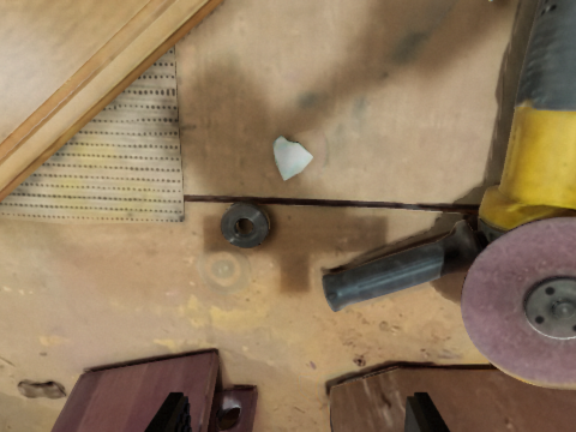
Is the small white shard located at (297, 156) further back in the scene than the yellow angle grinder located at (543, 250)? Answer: yes
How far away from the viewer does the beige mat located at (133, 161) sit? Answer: 11.1 inches
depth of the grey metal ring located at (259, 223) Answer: 11.3 inches
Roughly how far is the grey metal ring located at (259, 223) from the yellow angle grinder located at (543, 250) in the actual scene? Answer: 7.8 inches
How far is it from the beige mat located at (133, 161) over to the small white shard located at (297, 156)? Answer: 5.1 inches
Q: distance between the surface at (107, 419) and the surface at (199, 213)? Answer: 7.8 inches
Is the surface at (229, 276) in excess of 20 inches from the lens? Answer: no
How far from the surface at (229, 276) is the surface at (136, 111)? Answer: 6.2 inches
